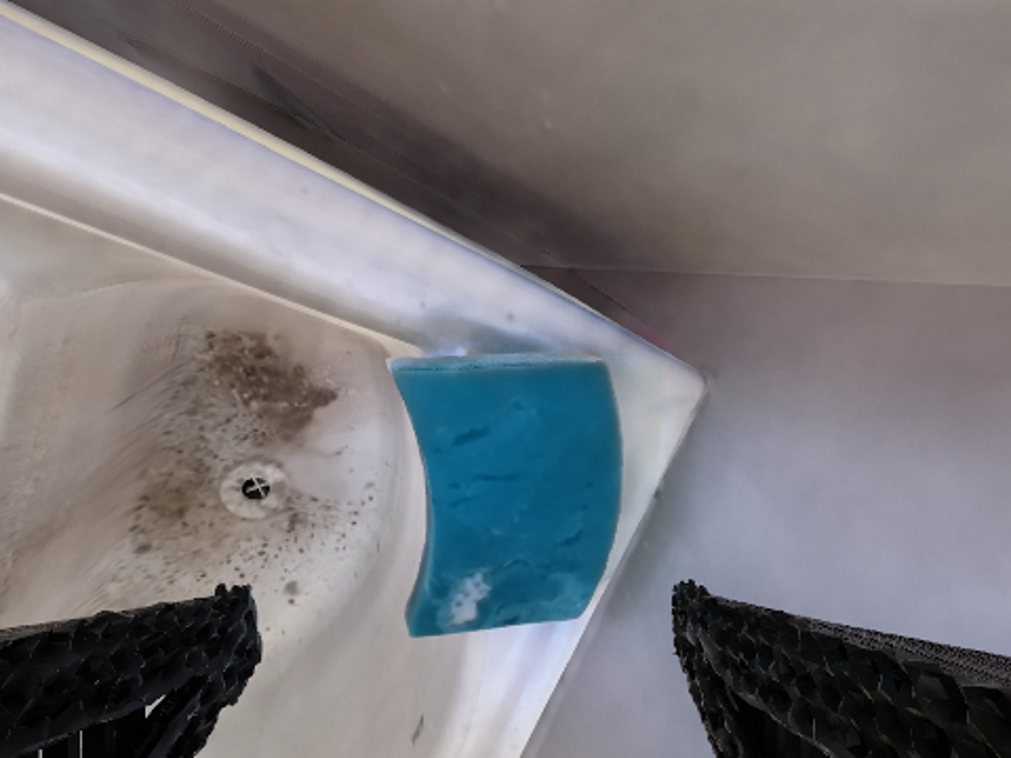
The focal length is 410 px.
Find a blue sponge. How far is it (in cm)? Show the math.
Position in the image: (550, 432)
Edges: (425, 496), (623, 482)
Size in pixels = √((623 - 425)² + (496 - 482)²) = 198 px
Real size ≈ 7.3 cm
Depth = focal length · real size / size in pixels = 410 · 7.3 / 198 = 15.1 cm
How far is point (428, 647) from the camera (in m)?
0.26
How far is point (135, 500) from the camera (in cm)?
33.6
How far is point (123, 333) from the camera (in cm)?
24.6
